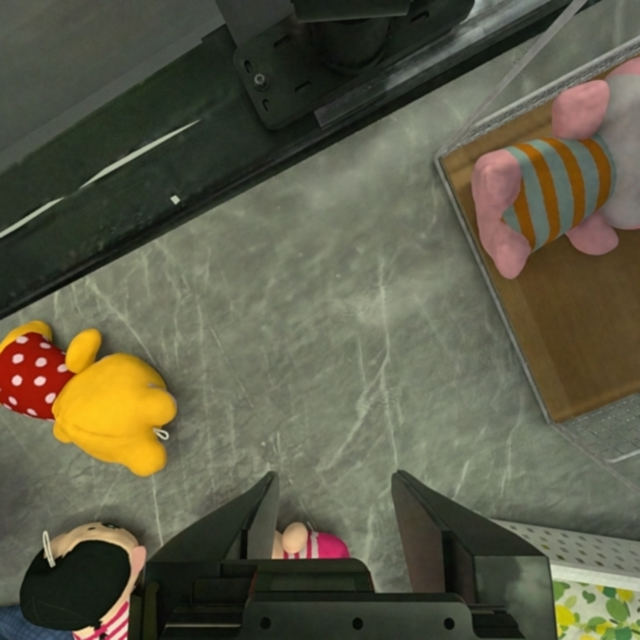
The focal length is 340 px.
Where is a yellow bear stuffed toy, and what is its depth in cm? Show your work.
Location: (74, 396)
Opposite edges: (3, 339), (166, 438)
Span in pixels = √((166 − 3)² + (438 − 339)²) = 191 px
True span ≈ 18.7 cm
Depth = focal length × true span ÷ span in pixels = 340 × 18.7 ÷ 191 = 33.3 cm
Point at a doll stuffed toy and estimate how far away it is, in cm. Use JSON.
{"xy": [90, 571], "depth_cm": 34.5}
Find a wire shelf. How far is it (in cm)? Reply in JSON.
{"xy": [529, 55], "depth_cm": 16.1}
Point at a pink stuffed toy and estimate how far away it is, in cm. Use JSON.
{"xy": [522, 197], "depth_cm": 25.5}
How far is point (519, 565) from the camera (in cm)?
9.1
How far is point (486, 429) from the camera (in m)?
0.368
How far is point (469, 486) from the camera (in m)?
0.381
